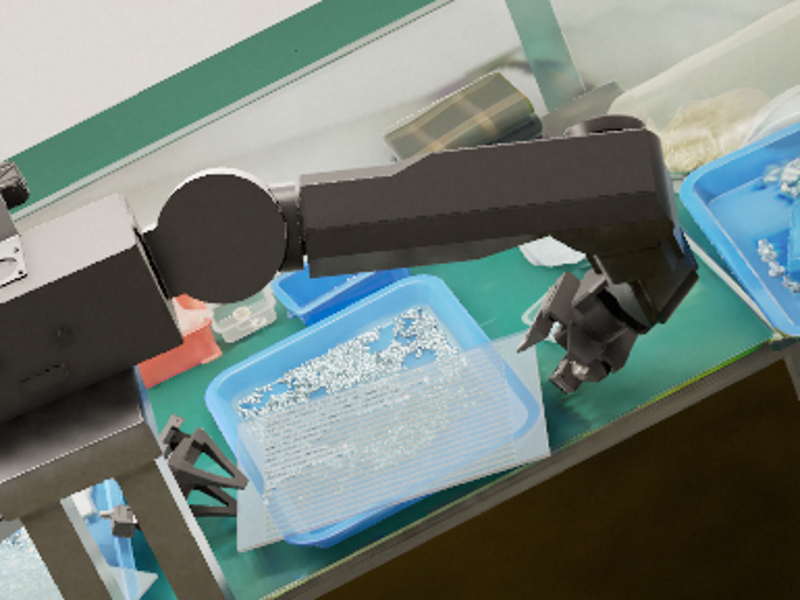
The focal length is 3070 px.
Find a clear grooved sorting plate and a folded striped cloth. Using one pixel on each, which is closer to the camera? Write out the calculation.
Clear grooved sorting plate: at (329, 484), depth ~ 322.4 cm
Folded striped cloth: at (437, 123), depth ~ 355.4 cm
Depths: 322.4 < 355.4
Closer to the camera: clear grooved sorting plate
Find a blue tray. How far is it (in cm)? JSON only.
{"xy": [387, 308], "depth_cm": 348.8}
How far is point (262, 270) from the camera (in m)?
2.80
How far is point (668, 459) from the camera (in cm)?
444.1
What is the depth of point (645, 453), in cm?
447.3
